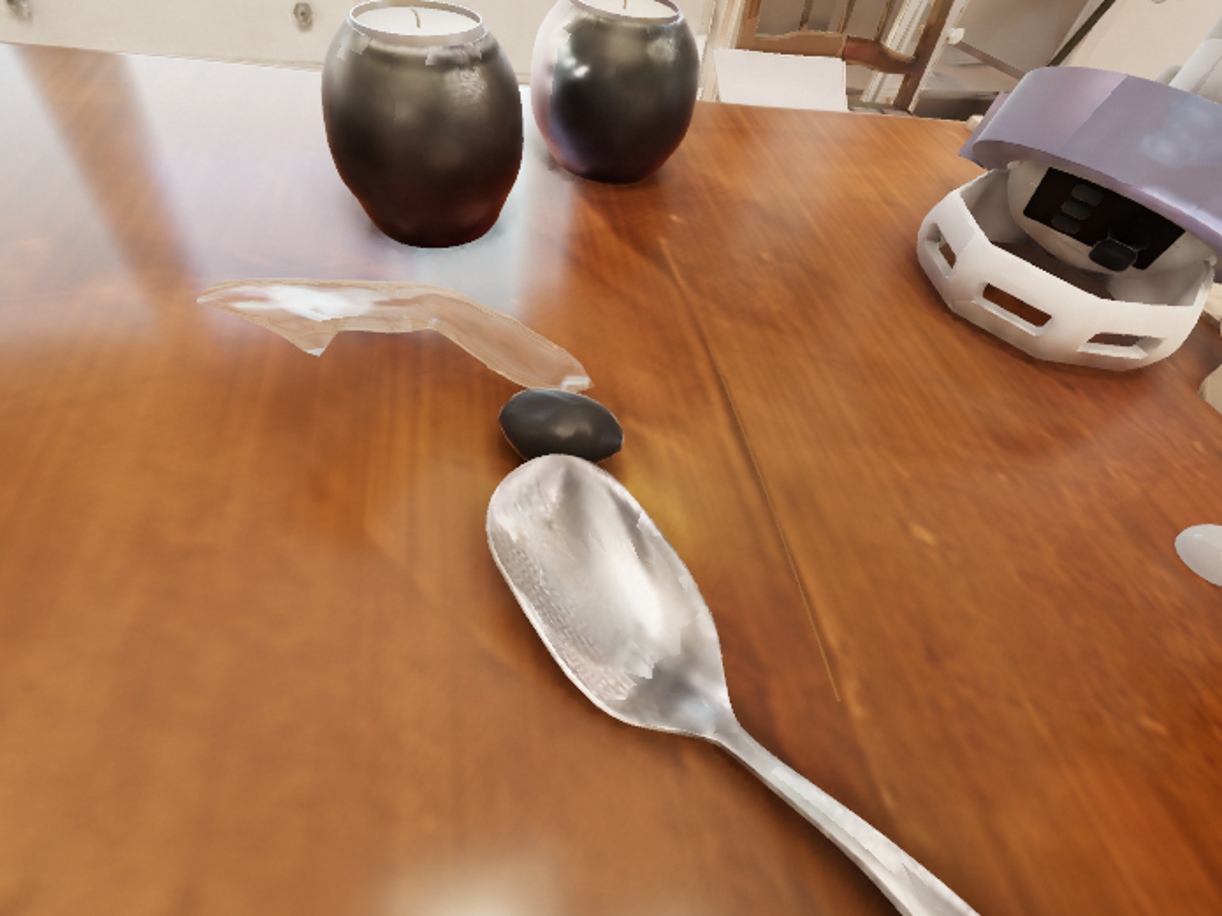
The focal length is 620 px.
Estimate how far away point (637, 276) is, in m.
0.218
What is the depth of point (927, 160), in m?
0.313
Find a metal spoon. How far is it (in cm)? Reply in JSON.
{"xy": [632, 609], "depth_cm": 13.6}
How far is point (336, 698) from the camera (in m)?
0.119
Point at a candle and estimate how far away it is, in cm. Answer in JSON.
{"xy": [637, 0], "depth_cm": 23.8}
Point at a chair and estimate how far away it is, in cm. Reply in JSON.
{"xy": [876, 57], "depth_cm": 128.0}
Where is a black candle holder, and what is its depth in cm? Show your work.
Pixel: (452, 157)
Edge pixels: (325, 126), (523, 139)
Size in pixels = √((523 − 325)² + (139 − 126)²) = 198 px
Real size ≈ 6.1 cm
Depth = focal length × real size ÷ size in pixels = 620 × 6.1 ÷ 198 = 19.1 cm
